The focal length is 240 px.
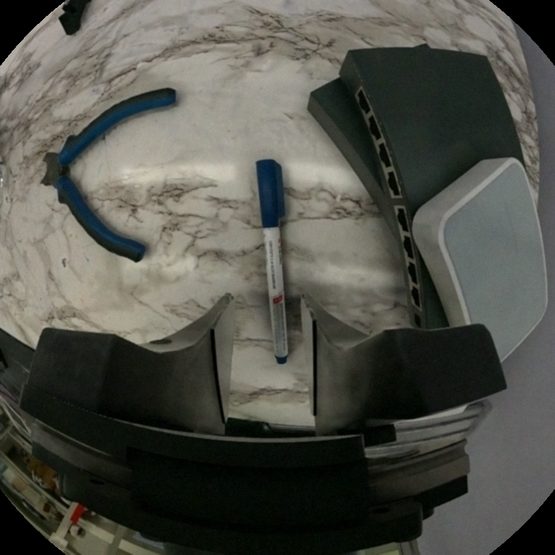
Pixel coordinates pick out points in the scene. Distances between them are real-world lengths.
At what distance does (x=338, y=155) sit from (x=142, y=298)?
0.177 meters

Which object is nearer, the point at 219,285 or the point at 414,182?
the point at 414,182

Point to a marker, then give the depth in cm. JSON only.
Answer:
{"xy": [274, 248], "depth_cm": 14.5}

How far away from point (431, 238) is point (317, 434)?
0.327ft

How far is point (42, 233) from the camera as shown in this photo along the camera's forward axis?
157 millimetres

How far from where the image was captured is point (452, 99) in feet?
0.242

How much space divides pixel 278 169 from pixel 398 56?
9.5cm

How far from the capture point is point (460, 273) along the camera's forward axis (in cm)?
7.7

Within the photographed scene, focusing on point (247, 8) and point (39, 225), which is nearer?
point (247, 8)

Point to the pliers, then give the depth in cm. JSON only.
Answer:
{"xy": [166, 94], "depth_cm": 11.4}

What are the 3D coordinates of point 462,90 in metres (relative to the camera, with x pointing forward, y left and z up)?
(0.071, -0.097, 0.098)

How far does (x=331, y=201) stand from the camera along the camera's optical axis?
14.5 centimetres

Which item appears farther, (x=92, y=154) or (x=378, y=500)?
(x=92, y=154)

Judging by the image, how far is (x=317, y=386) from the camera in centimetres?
9.8

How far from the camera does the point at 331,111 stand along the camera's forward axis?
0.342 ft

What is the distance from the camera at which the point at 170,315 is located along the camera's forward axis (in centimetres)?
17.4

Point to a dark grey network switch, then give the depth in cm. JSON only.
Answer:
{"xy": [327, 107], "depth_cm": 10.3}

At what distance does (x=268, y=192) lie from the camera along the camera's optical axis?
13.4 cm

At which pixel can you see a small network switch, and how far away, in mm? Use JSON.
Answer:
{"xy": [496, 235], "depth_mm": 71}

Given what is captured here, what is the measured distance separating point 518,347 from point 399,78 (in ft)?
1.036

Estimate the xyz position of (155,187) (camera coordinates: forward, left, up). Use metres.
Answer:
(0.146, 0.086, 0.063)
